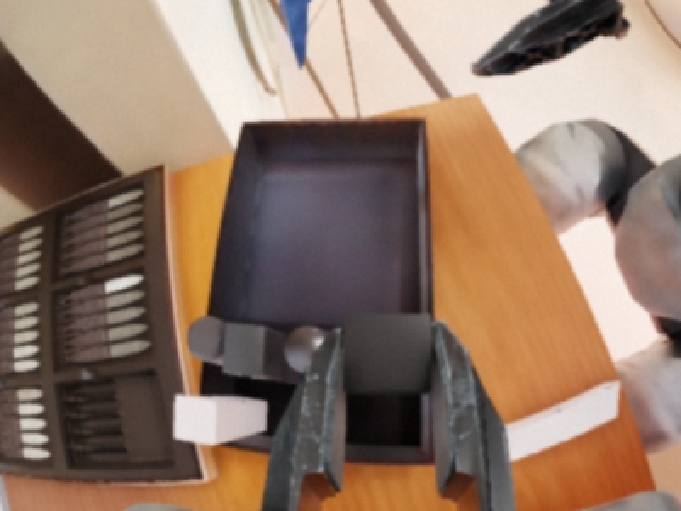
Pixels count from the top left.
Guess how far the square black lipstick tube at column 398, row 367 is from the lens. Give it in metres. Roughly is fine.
0.11 metres.
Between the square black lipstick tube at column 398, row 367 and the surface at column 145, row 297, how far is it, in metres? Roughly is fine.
0.21 metres.
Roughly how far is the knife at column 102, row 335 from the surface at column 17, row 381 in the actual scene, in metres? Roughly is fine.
0.10 metres.
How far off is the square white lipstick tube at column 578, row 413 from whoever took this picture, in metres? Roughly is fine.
0.18 metres.
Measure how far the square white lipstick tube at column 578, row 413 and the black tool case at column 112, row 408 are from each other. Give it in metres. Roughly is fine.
0.29 metres.
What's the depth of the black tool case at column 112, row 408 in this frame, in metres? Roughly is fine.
0.22 metres.
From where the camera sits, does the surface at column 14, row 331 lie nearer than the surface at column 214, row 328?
No.
